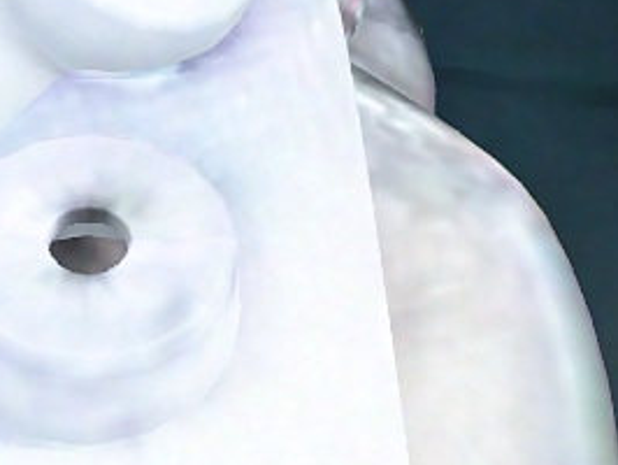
The spot at pixel column 210, row 261 is at a depth of 16.1 centimeters.
The scene depth at the spot at pixel column 191, row 215 is 16.4 centimeters.
From the viewpoint of this photo, the spot at pixel column 523, row 259 is 19.6 centimeters away.
Relative to the camera, the spot at pixel column 261, row 254 sits at a depth of 17.5 centimeters.
From the viewpoint of this photo, the spot at pixel column 221, row 140 is 18.6 centimeters away.
The distance of the spot at pixel column 254, row 291 from the spot at pixel column 221, row 140 is about 2.1 centimeters.
Taking the spot at pixel column 254, row 291 as the reference, the spot at pixel column 598, row 277 is farther away by 5.7 centimeters.
The distance of the spot at pixel column 598, row 277 from the spot at pixel column 210, row 261 is about 8.3 centimeters.
